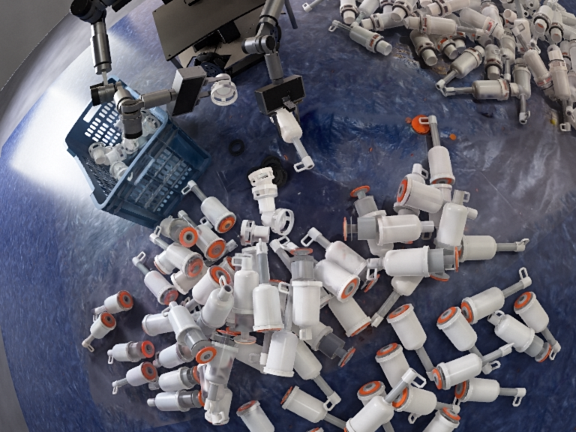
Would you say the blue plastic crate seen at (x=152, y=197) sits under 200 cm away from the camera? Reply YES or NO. YES
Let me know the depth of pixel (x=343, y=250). 81.3 cm
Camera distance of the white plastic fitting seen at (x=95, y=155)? 110.6 cm
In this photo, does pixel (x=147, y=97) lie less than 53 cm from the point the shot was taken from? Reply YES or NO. NO
